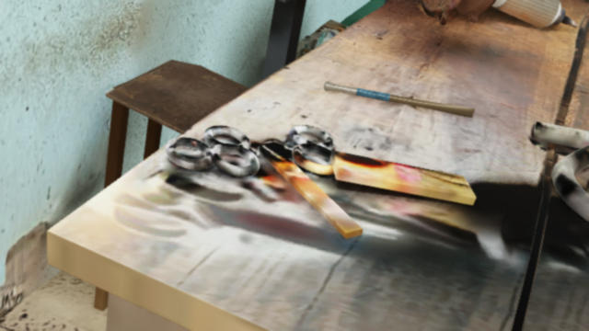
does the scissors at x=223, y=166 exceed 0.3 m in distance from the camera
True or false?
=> true
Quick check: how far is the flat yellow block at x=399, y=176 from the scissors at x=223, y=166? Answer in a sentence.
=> The direct distance between the flat yellow block at x=399, y=176 and the scissors at x=223, y=166 works out to 0.17 m.
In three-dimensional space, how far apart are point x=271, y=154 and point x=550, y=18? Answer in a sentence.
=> The distance of point x=271, y=154 from point x=550, y=18 is about 0.82 m.
